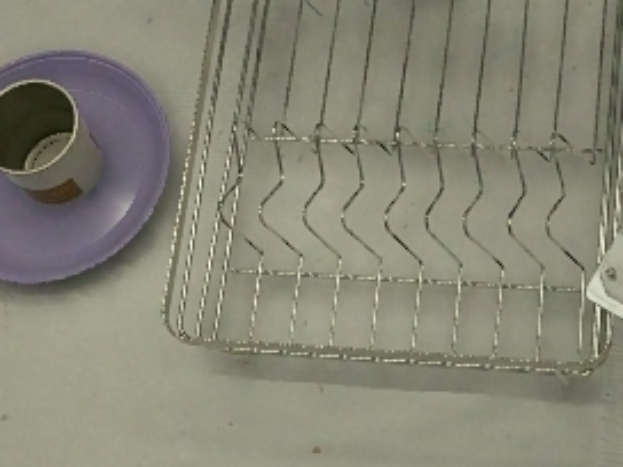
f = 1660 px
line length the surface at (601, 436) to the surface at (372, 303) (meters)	0.2
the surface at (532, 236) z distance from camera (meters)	1.2
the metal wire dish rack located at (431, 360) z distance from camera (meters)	1.1
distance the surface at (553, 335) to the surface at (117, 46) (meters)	0.4
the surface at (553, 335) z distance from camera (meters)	1.2
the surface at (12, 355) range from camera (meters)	1.3
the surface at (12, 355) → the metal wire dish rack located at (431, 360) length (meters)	0.3
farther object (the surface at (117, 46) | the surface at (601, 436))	surface at (117, 46)
